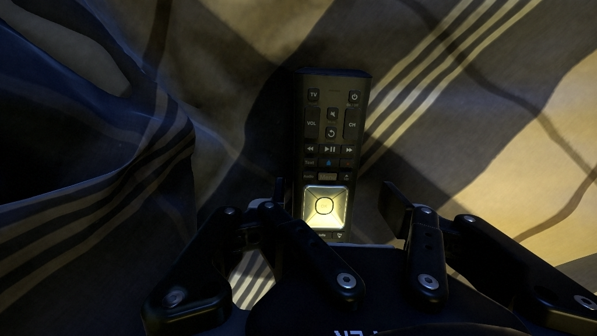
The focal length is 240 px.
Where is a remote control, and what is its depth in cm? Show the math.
Pixel: (325, 166)
Edges: (293, 153), (360, 156)
Apparent span = sqrt((360 - 293)**2 + (156 - 153)**2) = 67 px
Physical span ~ 4.7 cm
Depth = focal length * physical span / apparent span = 240 * 4.7 / 67 = 16.8 cm
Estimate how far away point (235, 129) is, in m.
0.169
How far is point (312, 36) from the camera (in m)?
0.154
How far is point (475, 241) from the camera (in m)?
0.117
